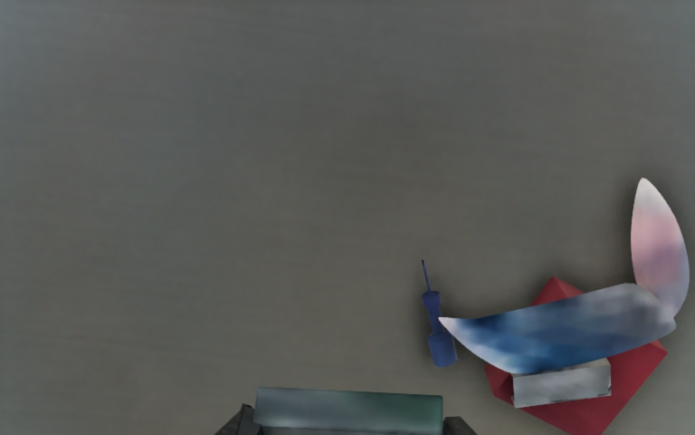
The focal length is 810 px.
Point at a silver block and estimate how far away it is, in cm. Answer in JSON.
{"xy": [570, 377], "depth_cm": 25.0}
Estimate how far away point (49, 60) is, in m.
0.233
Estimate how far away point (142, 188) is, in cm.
24.7
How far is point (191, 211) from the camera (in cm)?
25.1
